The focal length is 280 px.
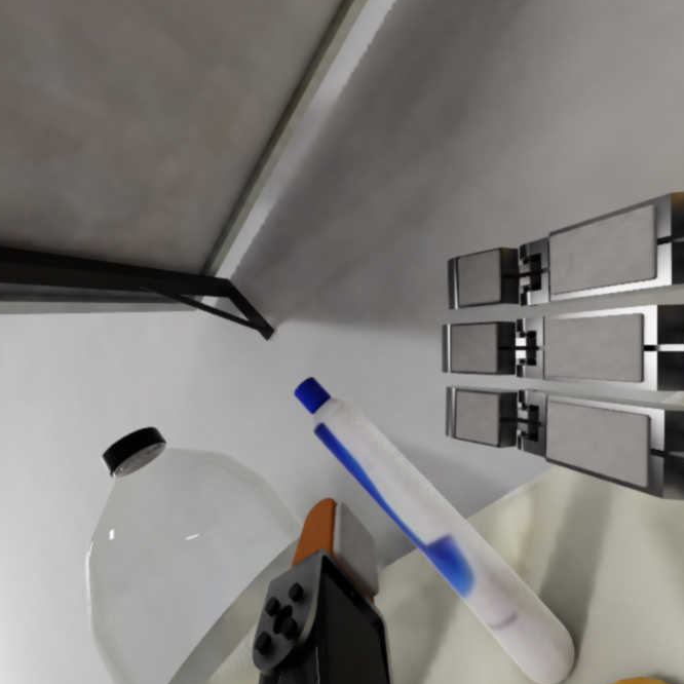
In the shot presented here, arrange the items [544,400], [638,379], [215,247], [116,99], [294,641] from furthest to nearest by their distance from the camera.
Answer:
[215,247], [116,99], [544,400], [638,379], [294,641]

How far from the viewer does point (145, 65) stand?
20.3 cm

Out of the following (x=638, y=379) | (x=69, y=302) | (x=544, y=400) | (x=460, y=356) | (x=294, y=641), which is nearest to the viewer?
(x=294, y=641)

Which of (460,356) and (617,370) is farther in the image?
(460,356)

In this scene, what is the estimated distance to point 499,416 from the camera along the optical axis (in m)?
0.146

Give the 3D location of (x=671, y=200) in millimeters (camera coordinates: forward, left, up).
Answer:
(100, -112, 47)

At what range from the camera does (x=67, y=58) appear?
176mm

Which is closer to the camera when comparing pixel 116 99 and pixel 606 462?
pixel 606 462

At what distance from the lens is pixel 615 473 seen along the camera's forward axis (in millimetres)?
108

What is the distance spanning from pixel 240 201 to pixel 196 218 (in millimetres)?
56

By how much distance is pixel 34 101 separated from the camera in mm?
177

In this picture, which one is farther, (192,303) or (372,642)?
(192,303)

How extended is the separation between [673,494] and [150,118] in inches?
14.79

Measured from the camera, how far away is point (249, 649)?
16.6cm

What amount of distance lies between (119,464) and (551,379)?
33.0 cm

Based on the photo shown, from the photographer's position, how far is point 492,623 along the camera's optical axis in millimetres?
142

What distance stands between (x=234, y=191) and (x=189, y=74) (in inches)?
4.36

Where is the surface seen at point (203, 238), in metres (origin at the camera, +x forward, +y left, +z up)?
(0.345, 0.171, 0.125)

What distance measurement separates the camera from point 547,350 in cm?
13.2

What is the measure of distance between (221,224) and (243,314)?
118mm

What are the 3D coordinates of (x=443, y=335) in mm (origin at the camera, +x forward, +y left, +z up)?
(170, -60, 3)

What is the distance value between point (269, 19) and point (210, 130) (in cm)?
9.8

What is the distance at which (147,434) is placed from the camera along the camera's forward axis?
26.2cm
